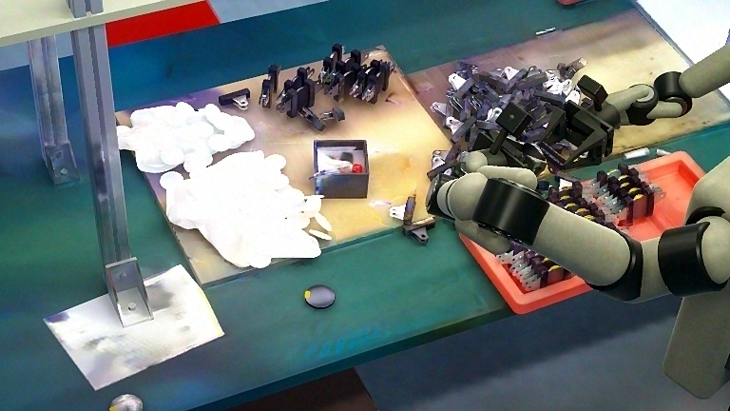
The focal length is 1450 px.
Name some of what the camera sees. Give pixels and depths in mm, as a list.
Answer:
- metal post (102, 165): 2236 mm
- black open box (329, 180): 2570 mm

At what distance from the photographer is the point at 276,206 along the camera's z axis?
255.3cm

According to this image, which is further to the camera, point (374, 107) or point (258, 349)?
point (374, 107)

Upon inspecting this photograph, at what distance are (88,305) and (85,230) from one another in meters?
0.178

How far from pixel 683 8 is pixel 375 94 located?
73.8 cm

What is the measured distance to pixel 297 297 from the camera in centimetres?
245.4

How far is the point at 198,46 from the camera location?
291.6 cm

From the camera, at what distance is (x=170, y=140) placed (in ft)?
8.667

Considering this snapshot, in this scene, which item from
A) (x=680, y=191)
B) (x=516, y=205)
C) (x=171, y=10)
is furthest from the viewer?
(x=171, y=10)

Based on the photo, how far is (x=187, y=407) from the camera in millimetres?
2281

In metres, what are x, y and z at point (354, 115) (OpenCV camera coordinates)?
(-0.021, -0.171, 2.769)

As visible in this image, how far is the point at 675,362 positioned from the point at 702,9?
1.078m

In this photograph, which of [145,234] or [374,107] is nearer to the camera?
[145,234]

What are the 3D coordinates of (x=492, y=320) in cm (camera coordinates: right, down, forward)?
(21.8, 19.5, 247.2)

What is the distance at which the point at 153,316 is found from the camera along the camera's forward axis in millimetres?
2396

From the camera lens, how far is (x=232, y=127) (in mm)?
2685

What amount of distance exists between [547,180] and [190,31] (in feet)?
2.619

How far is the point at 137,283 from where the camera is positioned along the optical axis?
2431 mm
